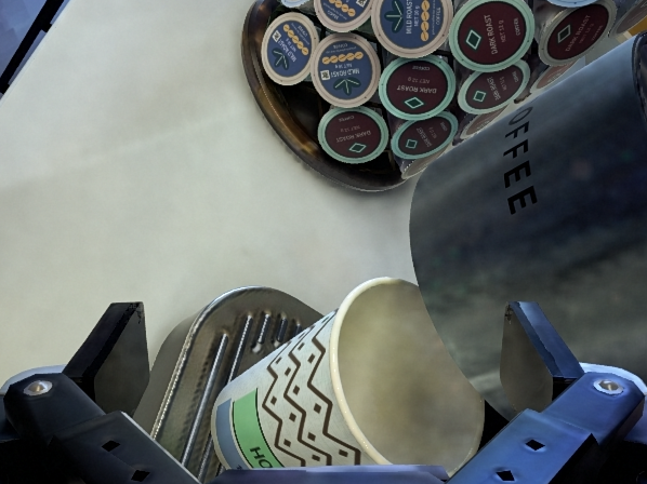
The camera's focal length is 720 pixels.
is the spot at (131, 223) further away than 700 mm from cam no
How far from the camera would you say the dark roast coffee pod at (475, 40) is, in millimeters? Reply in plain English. It's roughly 431 mm from the lens.
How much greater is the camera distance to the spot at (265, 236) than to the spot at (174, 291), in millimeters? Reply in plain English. My estimate is 65 mm.
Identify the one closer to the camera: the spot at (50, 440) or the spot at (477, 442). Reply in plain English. The spot at (50, 440) is closer to the camera.
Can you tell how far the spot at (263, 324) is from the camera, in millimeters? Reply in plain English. Maybe 408 mm.
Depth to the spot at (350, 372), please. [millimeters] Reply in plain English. About 372 mm from the camera.
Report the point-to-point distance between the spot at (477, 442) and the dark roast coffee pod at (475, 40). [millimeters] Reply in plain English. ~242 mm
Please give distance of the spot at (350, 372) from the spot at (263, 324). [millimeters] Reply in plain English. Just about 63 mm.
